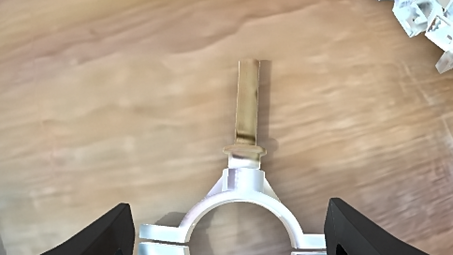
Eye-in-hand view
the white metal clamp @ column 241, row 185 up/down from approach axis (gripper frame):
down: 0.03m
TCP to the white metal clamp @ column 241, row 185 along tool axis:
0.05m
